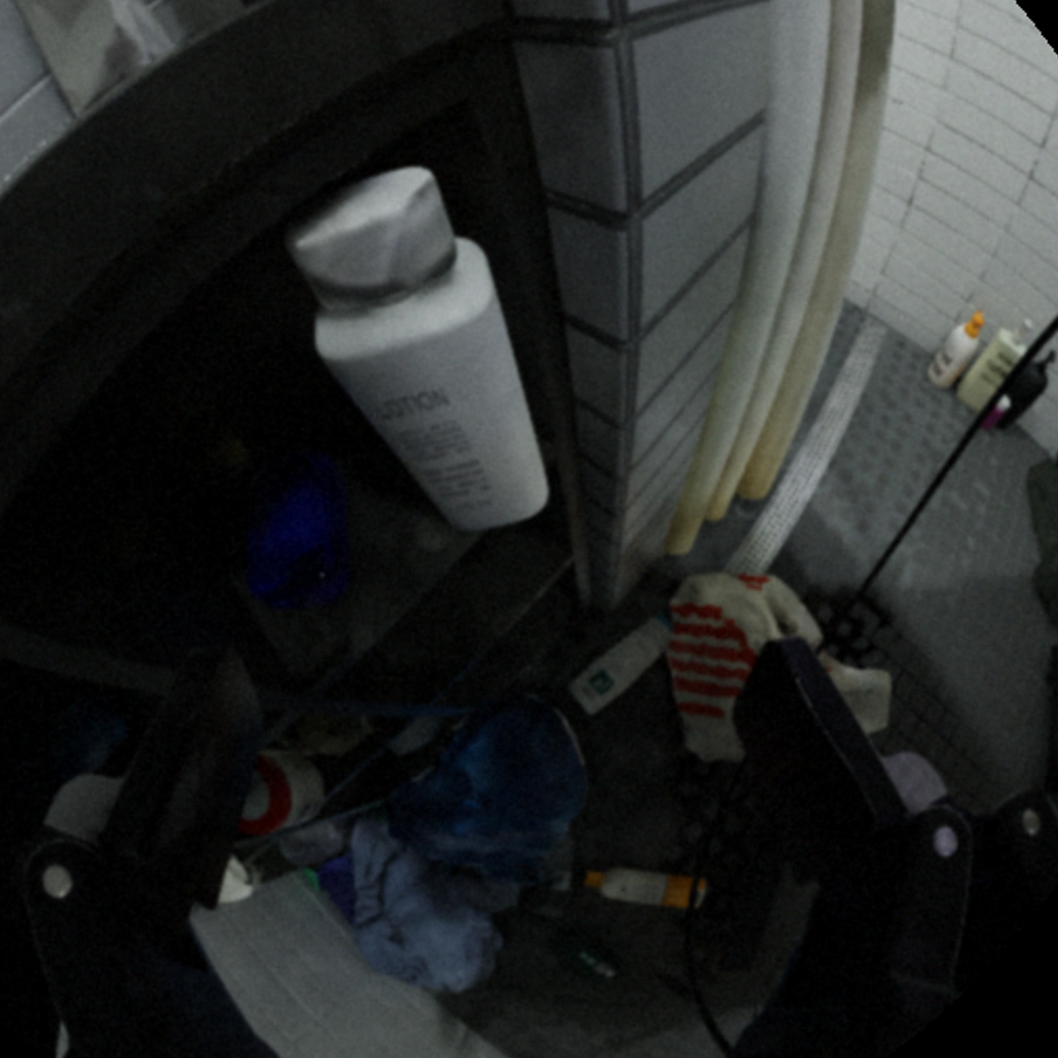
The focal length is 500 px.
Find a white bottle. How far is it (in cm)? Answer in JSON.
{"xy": [368, 243], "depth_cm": 13.5}
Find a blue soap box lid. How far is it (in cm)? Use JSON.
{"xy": [284, 551], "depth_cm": 30.8}
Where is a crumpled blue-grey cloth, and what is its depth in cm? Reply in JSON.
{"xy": [414, 900], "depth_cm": 59.2}
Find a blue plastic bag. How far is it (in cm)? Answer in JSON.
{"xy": [497, 764], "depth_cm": 59.0}
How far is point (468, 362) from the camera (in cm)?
17.4
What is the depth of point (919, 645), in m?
0.637
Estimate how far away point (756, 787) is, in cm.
63.5
